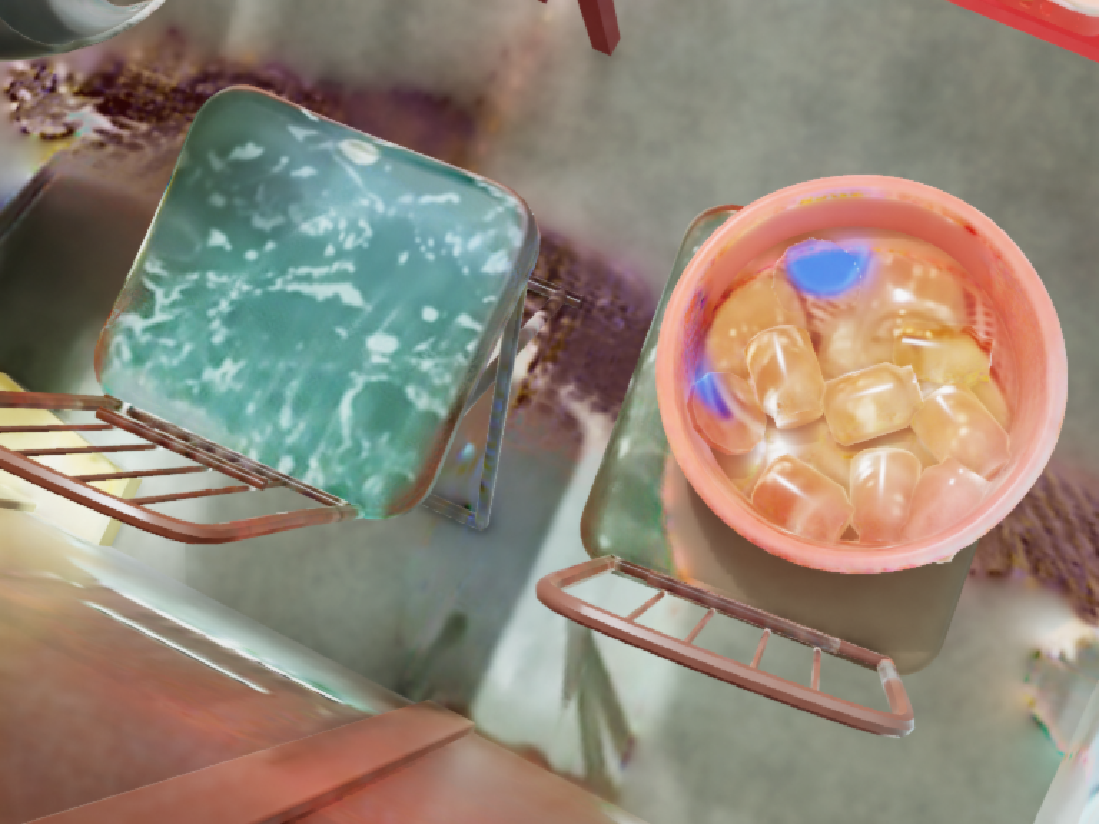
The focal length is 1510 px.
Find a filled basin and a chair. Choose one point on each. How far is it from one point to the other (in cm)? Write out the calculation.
Filled basin: pixel (903, 349), depth ≈ 135.4 cm
Chair: pixel (361, 381), depth ≈ 148.5 cm
Offset across the image ≈ 50.4 cm
Depth offset = 148.5 − 135.4 = 13.1 cm
Straight-line distance = √(offset across the image² + depth offset²) = √(50.4² + 13.1²) = 52.1 cm
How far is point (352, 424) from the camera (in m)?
1.481
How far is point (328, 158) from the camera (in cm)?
151.2
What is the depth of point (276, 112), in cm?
152.3
